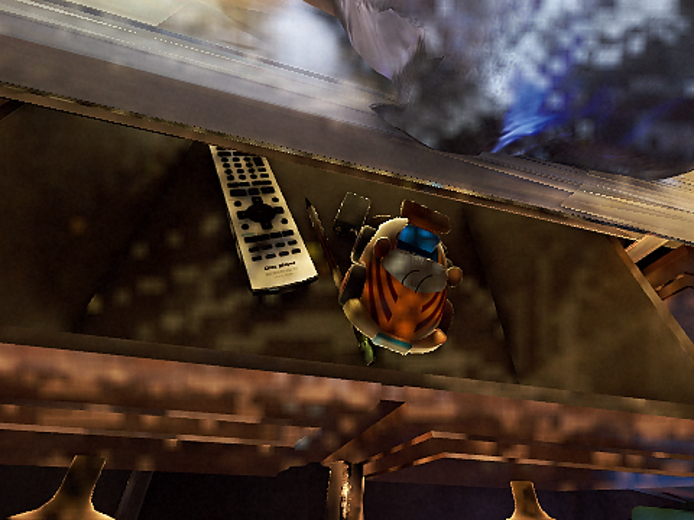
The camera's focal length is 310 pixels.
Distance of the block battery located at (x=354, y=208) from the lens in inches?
12 in
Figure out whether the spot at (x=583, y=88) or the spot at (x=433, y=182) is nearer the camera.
the spot at (x=583, y=88)
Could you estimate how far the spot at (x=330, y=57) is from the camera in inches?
5 in
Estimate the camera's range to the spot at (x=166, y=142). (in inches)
11 in
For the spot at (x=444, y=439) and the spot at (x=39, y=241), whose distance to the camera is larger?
the spot at (x=39, y=241)
